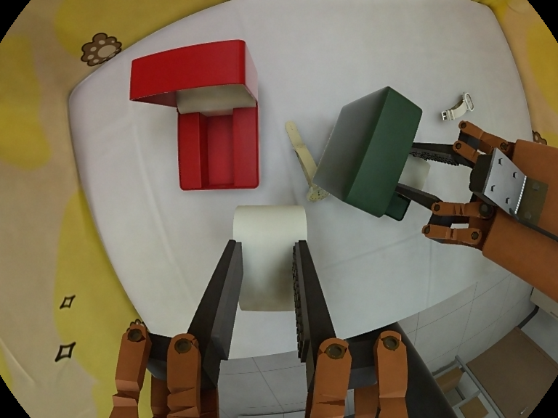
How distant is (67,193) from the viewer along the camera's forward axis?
0.254 meters

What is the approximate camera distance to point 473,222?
4.45 inches

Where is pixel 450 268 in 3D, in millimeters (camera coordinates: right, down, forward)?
(337, 116, 340)

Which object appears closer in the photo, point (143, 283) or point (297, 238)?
point (297, 238)

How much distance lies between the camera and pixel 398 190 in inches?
7.45

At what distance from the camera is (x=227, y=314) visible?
8.2cm

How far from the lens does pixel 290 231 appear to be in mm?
125

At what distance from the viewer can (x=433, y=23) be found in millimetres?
238

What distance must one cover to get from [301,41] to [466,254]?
487 millimetres

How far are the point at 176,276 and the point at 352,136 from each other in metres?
0.333

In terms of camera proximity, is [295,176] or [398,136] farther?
[295,176]

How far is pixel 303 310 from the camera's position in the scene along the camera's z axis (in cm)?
7.9

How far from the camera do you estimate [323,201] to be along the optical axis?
0.310m

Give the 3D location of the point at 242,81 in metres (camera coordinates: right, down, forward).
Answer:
(-0.026, -0.092, 0.142)

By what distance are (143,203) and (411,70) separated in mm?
477

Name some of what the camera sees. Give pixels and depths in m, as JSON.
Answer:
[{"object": "green watch box", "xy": [356, 143], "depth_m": 0.165}, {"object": "cream square watch", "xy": [454, 110], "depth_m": 0.249}, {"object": "red watch box", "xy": [216, 125], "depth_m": 0.280}]

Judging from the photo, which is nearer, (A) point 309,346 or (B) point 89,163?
(A) point 309,346

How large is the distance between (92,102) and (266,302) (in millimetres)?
430
